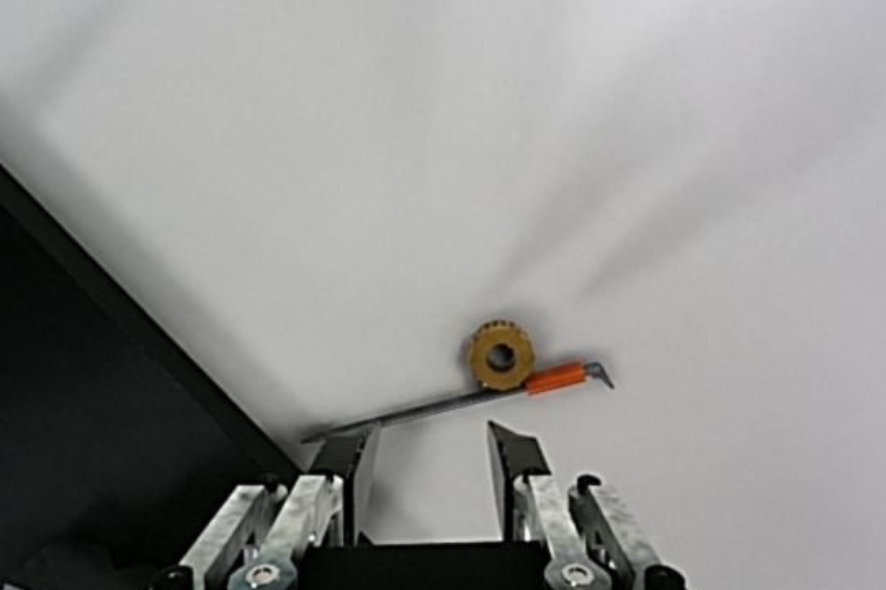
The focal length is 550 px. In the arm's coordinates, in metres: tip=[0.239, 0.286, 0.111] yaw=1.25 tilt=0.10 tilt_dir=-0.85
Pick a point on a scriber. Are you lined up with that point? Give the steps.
Scriber: at (569, 373)
Spot straight below the gripper: (441, 375)
Error right in the image ≈ 0.056 m
Error up in the image ≈ 0.006 m
Image right, in the arm's axes = (cos(yaw), sin(yaw)) = (cos(1.25), sin(1.25)) = (0.315, 0.949)
Image up, in the arm's axes = (-sin(yaw), cos(yaw)) = (-0.949, 0.315)
Move = error right × image right + error up × image up = 0.056 × (0.315, 0.949) + 0.006 × (-0.949, 0.315) = (0.012, 0.055) m
Target = tip + move = (0.239, 0.286) + (0.012, 0.055) = (0.251, 0.341) m
Distance to move = √(0.012² + 0.055²) = 0.056 m
Lined up (within 0.02 m)? 0.056 ≥ 0.02, so no
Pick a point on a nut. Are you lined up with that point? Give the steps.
Nut: at (496, 334)
Spot straight below the gripper: (441, 375)
Error right in the image ≈ 0.024 m
Error up in the image ≈ 0.024 m
Image right, in the arm's axes = (cos(yaw), sin(yaw)) = (cos(1.25), sin(1.25)) = (0.315, 0.949)
Image up, in the arm's axes = (-sin(yaw), cos(yaw)) = (-0.949, 0.315)
Move = error right × image right + error up × image up = 0.024 × (0.315, 0.949) + 0.024 × (-0.949, 0.315) = (-0.015, 0.030) m
Target = tip + move = (0.239, 0.286) + (-0.015, 0.030) = (0.224, 0.316) m
Distance to move = √((-0.015)² + 0.030²) = 0.034 m
Lined up (within 0.02 m)? 0.034 ≥ 0.02, so no
